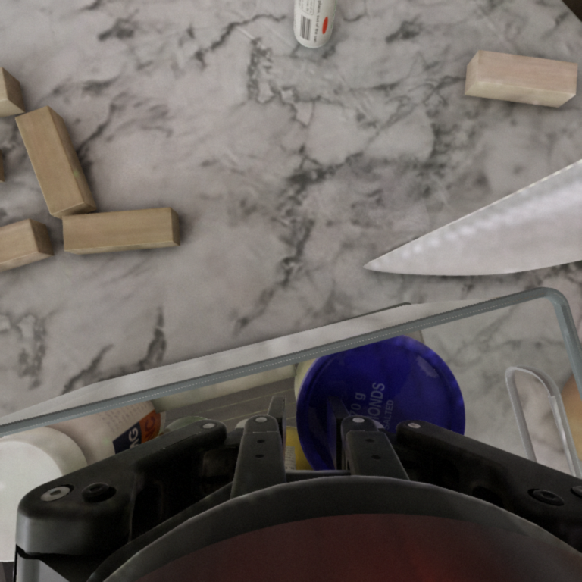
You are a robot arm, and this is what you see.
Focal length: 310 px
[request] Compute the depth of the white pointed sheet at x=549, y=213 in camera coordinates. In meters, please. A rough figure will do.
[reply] 0.09 m
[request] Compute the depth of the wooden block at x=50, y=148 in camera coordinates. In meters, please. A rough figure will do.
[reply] 0.22 m
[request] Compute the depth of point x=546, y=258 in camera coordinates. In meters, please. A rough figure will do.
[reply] 0.16 m
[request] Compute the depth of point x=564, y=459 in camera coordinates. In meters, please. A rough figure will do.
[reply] 0.23 m
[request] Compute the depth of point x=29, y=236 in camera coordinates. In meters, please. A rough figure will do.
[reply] 0.22 m
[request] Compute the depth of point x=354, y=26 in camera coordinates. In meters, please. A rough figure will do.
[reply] 0.25 m
